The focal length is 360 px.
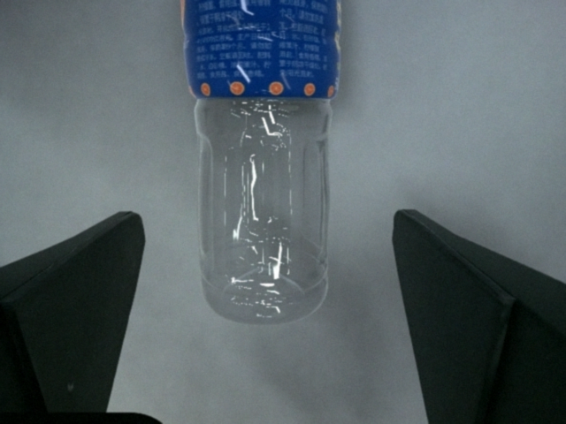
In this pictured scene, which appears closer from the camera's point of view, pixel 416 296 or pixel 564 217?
pixel 416 296

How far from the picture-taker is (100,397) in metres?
0.096

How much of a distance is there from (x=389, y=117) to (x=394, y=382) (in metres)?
0.177

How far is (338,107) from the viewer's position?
0.621 ft

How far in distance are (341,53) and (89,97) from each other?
0.435 ft

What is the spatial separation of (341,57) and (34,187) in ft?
0.601

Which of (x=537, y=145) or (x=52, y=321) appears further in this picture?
(x=537, y=145)

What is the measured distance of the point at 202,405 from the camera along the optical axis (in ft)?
0.818

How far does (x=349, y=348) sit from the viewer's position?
0.236 metres

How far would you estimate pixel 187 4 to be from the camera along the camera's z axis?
0.417ft

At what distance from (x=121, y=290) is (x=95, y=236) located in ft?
0.066

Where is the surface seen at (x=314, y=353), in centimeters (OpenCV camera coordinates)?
(2.1, 9.4, 23.7)

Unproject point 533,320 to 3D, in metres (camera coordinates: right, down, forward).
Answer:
(0.044, 0.019, 0.062)

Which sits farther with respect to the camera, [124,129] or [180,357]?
[180,357]

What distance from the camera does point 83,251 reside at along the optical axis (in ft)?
0.288

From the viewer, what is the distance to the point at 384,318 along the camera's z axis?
22.9 cm

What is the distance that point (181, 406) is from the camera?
24.9cm

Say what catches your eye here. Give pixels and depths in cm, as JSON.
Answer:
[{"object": "clear plastic bottle", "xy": [277, 233], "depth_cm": 14.5}]
